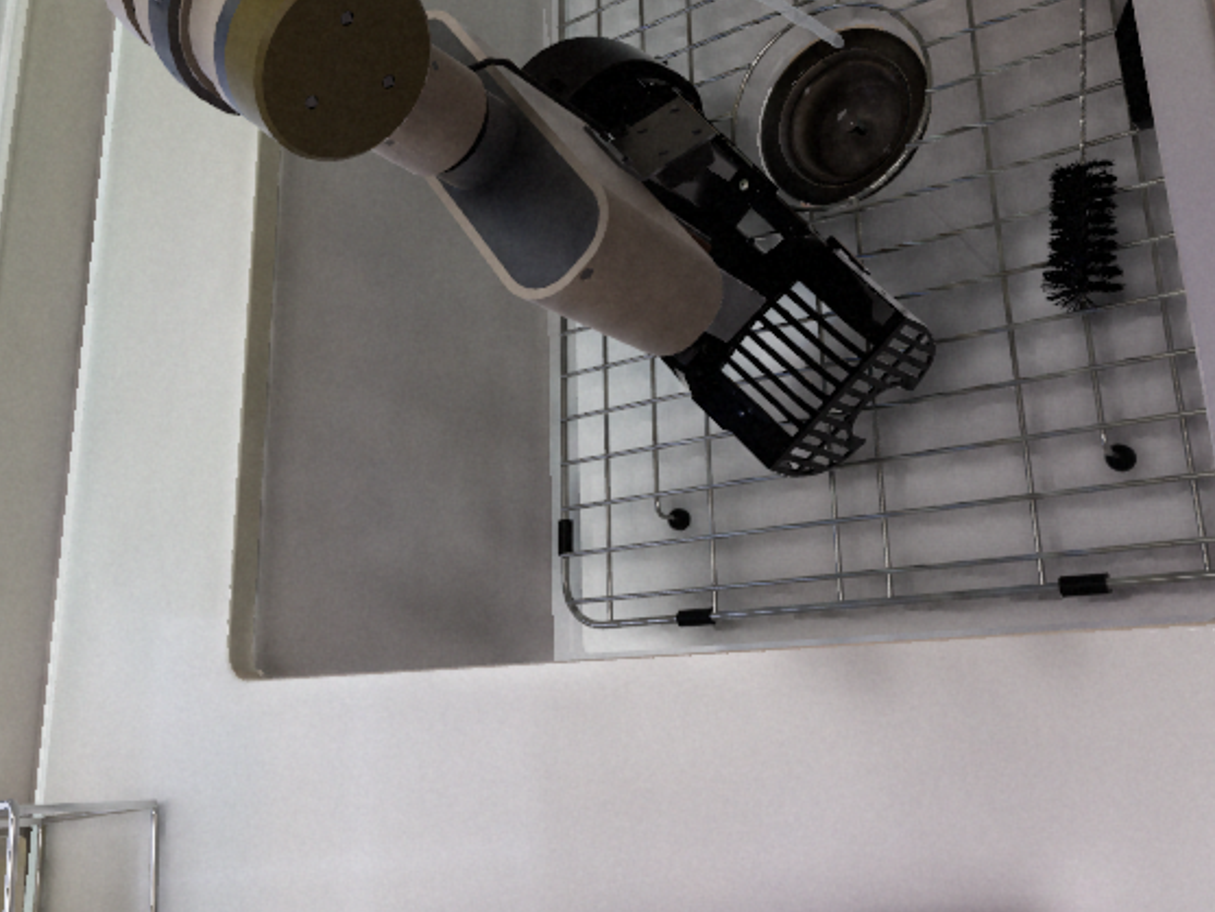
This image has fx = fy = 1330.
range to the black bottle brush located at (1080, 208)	610mm
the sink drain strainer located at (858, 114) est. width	76mm
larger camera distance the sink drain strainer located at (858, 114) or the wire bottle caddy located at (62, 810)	the sink drain strainer
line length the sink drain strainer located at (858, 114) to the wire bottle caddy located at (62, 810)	561mm
